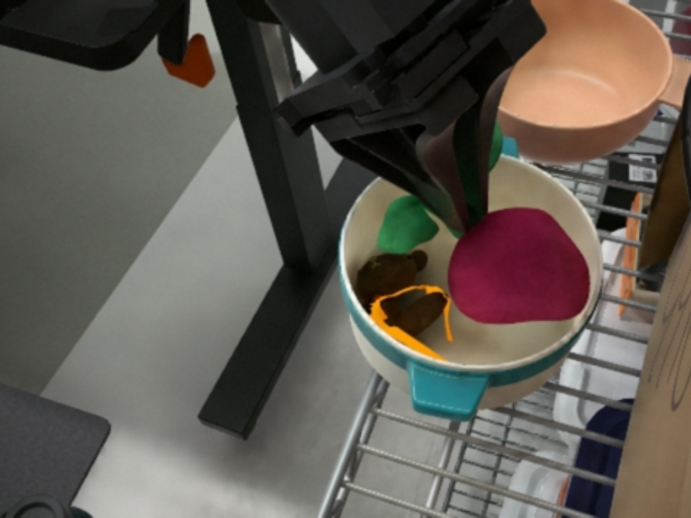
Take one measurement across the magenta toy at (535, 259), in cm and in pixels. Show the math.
Real size: about 6.1 cm
Edges: (449, 265), (584, 257)
Size in pixels = sqrt((584 - 449)^2 + (265 - 257)^2) = 135 px
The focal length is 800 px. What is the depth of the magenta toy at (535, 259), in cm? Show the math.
Distance from the camera = focal length * real size / size in pixels = 800 * 6.1 / 135 = 36.1 cm
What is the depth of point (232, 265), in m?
1.361
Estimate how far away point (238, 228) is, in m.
1.406
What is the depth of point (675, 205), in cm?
39.4
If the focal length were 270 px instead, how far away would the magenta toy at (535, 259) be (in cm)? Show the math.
Distance from the camera = focal length * real size / size in pixels = 270 * 6.1 / 135 = 12.2 cm
